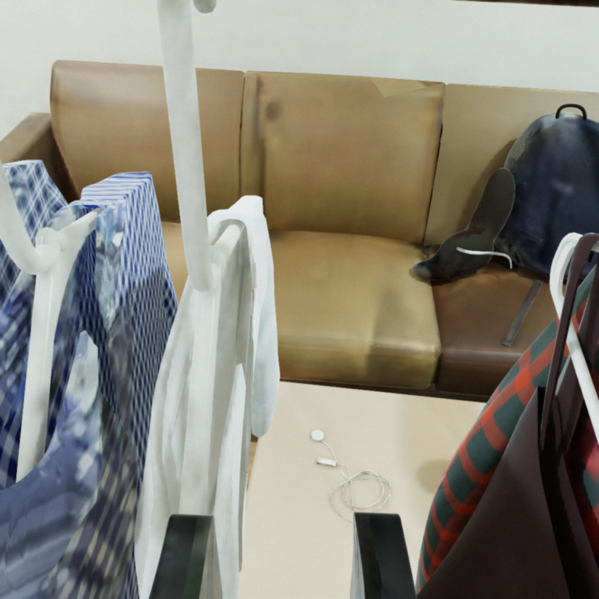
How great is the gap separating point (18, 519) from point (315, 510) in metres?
1.009

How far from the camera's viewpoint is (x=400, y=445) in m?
1.219

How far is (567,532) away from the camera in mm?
353

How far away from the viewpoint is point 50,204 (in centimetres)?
41.4

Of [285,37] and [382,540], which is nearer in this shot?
[382,540]

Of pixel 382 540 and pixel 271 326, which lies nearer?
pixel 382 540

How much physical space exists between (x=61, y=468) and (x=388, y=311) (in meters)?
1.412

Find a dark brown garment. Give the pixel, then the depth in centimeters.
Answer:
(548,533), 33.8 centimeters

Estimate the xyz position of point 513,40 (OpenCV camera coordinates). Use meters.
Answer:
(0.625, -0.759, 1.733)

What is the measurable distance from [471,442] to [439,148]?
1.370 m

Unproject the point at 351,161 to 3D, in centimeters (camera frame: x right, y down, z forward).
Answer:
(15.5, -41.0, 175.5)

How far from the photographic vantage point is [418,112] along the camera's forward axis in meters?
1.715

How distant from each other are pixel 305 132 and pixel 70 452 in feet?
5.456

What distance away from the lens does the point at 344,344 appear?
1.459 meters

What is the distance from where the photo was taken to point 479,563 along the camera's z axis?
0.436m

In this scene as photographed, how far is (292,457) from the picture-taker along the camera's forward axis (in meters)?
1.191

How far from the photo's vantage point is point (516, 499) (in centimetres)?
39.0

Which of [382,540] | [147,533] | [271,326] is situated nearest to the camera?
[382,540]
